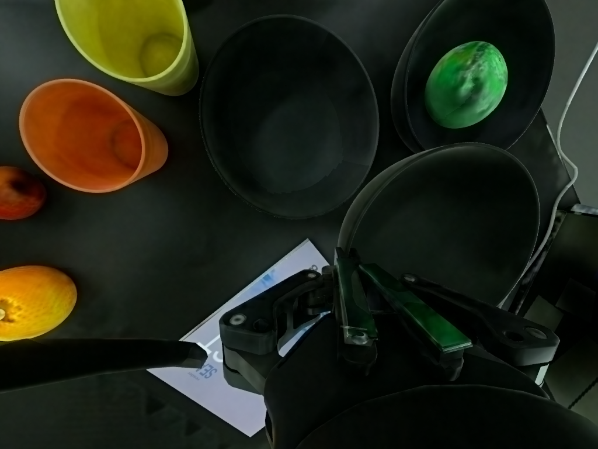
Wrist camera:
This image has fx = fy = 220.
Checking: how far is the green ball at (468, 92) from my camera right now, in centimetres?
Roughly 21.6cm

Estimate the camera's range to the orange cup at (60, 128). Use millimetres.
Roughly 179mm

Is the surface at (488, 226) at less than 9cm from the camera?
No

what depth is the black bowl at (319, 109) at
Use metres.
Roughly 0.257m

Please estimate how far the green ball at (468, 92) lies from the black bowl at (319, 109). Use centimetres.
Roughly 14.6cm

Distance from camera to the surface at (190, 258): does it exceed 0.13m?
Yes

